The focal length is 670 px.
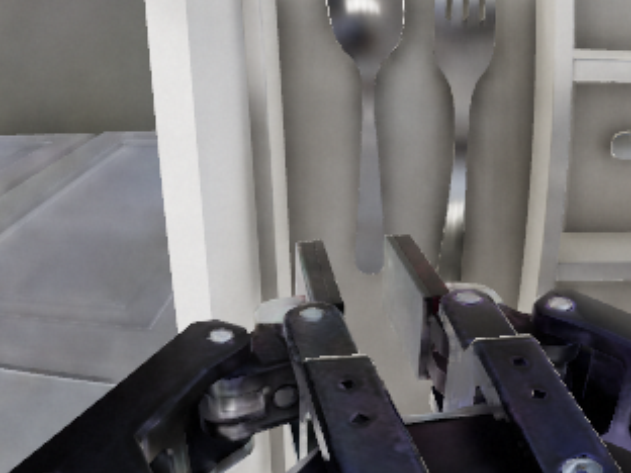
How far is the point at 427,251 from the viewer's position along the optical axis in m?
0.278

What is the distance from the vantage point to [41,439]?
31.6 centimetres

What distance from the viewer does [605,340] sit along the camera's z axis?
4.69 inches

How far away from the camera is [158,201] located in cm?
65.7

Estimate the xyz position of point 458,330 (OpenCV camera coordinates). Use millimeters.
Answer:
(27, 18, 123)

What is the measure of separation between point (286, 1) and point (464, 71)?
73mm

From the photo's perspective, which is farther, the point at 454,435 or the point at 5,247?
the point at 5,247

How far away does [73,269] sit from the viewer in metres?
0.508

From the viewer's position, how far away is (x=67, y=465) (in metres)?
0.087

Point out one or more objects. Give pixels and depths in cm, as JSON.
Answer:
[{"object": "metal fork", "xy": [474, 53], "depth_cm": 24.0}]

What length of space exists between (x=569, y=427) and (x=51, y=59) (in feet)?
3.611

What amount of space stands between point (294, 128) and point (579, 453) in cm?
20.0

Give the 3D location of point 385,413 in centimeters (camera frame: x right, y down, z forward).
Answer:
(1.0, 2.6, 9.4)

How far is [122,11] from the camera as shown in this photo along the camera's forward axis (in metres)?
0.983

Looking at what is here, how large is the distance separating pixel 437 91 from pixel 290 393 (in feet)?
0.516

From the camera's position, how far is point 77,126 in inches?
42.09
